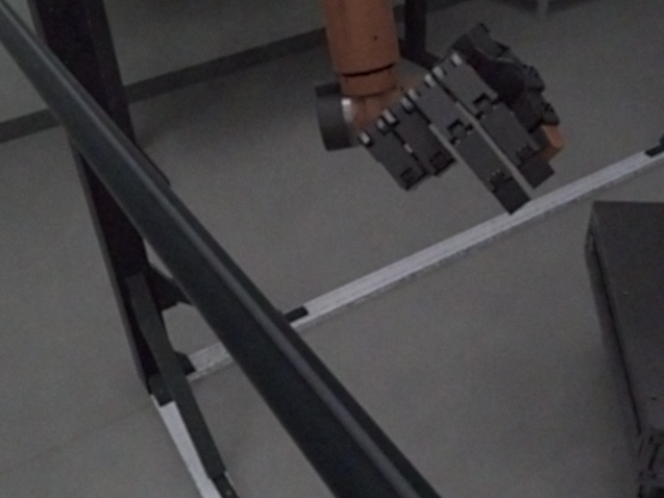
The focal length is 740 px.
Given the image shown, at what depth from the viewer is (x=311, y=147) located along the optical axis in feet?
8.619

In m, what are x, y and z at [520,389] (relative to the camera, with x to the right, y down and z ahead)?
(0.423, 0.315, 1.697)

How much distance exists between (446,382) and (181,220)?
128.6cm

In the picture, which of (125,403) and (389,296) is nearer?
(125,403)

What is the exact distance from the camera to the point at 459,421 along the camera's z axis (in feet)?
5.355

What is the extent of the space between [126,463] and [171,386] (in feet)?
0.742

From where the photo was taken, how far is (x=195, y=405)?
1511mm

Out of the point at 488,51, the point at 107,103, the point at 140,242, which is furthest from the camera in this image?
the point at 140,242

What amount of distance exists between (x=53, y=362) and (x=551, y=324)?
1242mm

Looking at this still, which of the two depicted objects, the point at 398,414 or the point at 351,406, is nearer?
the point at 351,406

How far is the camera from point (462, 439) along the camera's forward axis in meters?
1.595

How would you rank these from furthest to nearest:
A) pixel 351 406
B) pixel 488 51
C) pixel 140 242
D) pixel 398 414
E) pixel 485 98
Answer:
1. pixel 398 414
2. pixel 140 242
3. pixel 488 51
4. pixel 485 98
5. pixel 351 406

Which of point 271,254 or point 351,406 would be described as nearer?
point 351,406

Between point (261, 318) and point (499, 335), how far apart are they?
146.8 centimetres

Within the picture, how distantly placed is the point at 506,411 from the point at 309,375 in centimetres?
133.3

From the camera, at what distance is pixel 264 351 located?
43.7cm

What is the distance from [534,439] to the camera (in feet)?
5.205

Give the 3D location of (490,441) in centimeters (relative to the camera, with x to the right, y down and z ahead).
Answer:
(33.2, 40.5, 158.7)

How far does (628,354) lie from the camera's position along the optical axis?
4.098ft

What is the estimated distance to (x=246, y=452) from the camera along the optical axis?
5.220 ft

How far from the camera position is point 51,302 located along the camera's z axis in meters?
2.020

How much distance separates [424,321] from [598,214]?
0.534 metres

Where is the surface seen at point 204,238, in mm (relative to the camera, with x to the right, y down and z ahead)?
(-92, -8, 531)
